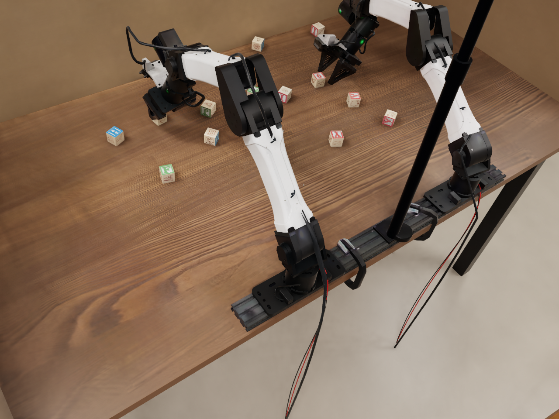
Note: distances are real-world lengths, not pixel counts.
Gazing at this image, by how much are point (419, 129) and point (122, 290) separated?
0.899 meters

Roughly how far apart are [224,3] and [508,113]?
877 millimetres

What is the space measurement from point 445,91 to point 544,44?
3.045 ft

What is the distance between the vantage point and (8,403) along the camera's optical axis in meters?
0.933

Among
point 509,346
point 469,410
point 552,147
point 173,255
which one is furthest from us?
point 509,346

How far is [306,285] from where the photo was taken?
1.081 meters

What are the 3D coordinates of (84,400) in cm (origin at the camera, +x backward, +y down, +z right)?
(-95.0, 33.2, -34.0)

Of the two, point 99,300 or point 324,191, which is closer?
point 99,300

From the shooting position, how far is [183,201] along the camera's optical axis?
49.40 inches

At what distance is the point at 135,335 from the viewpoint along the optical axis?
1035 mm

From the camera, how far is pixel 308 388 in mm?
1771

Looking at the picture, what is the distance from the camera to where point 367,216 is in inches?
50.63

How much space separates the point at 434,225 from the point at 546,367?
98.4 cm

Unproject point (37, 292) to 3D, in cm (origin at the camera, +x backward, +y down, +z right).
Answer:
(-107.1, 16.2, -47.4)

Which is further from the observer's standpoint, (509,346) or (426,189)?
(509,346)

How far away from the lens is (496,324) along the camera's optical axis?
78.71 inches

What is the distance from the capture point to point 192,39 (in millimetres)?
1532
